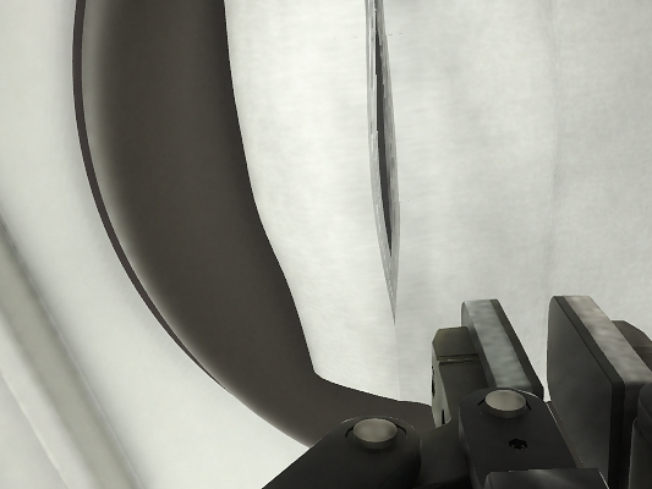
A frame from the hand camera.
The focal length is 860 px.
**Would you say the spot at pixel (114, 81) lies more than 50 cm from where the camera is? Write 1 for yes and 0 for no.**
0

**Estimate the distance that separates the spot at pixel (630, 117) and the spot at pixel (20, 355). Give it in centimetres.**
roughly 22.6 cm

**The spot at pixel (296, 318) is how far from the camera? Give it in centimetres.**
roughly 26.6 cm

**I need the actual distance from the spot at pixel (38, 128) to the spot at pixel (114, 81), not the on-screen one. Give it in centimetres.**
roughly 7.5 cm

**I want to know how far the spot at pixel (203, 243) is from the camera. Give it in centimetres.**
roughly 25.7 cm

**I'd like to know the distance between the spot at pixel (487, 97) and the spot at pixel (203, 243). Give it in centimetres.**
roughly 9.6 cm

**Camera-to-spot at pixel (487, 97) range? Give it in centimetres.**
roughly 21.0 cm

**Tell me how far into the scene the spot at pixel (630, 117) sits, measured from the camera. Give it in centimetres.**
roughly 21.8 cm

